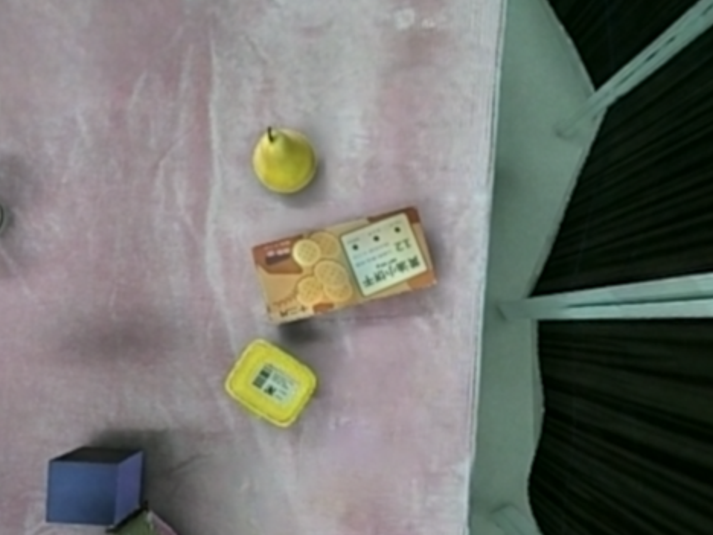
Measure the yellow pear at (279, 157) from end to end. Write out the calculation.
Actual size ~ 7.4 cm
Edge pixels: (256, 146), (313, 175)
Apparent size = sqrt((313 - 256)**2 + (175 - 146)**2) = 64 px
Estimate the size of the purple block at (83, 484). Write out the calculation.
Actual size ~ 10.1 cm
Edge pixels: (47, 483), (139, 488)
Apparent size = sqrt((139 - 47)**2 + (488 - 483)**2) = 92 px
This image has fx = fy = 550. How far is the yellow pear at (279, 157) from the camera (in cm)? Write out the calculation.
Depth = focal length * actual size / apparent size = 550 * 7.4 / 64 = 63.6 cm
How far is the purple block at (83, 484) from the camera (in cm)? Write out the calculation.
Depth = focal length * actual size / apparent size = 550 * 10.1 / 92 = 60.4 cm
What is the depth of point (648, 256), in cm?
74.2
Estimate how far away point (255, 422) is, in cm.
67.9
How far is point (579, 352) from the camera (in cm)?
96.5
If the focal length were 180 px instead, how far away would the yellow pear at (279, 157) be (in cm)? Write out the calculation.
Depth = focal length * actual size / apparent size = 180 * 7.4 / 64 = 20.8 cm
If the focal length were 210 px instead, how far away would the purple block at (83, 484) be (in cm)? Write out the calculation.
Depth = focal length * actual size / apparent size = 210 * 10.1 / 92 = 23.1 cm
